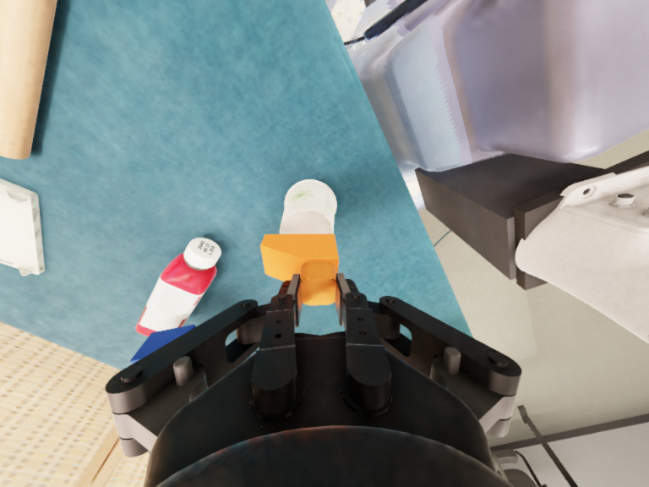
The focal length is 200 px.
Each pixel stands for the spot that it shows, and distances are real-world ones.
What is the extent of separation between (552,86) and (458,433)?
1.097 ft

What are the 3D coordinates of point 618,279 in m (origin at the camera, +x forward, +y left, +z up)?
(0.218, -0.317, -0.039)

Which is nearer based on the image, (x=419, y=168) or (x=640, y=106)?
(x=640, y=106)

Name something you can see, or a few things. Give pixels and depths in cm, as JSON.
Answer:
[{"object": "orange toy block", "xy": [313, 273], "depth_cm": 14.2}, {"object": "red bottle", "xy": [187, 282], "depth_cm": 26.6}]

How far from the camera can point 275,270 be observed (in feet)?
0.574

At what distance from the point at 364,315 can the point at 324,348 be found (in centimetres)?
2.2

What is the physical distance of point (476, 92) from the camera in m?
0.305

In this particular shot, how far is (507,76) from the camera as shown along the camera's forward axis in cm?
24.8

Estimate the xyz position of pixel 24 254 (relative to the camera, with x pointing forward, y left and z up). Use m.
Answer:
(0.288, 0.427, -0.016)

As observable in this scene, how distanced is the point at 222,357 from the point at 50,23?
0.309 meters

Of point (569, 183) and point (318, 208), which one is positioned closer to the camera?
point (318, 208)

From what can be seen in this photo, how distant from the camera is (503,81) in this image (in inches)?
10.09

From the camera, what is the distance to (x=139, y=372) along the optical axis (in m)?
0.063

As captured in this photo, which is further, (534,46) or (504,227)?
(504,227)

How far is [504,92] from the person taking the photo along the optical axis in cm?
26.4

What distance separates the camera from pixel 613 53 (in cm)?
18.0

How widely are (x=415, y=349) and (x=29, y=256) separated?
505mm

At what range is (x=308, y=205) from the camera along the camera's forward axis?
0.645 ft
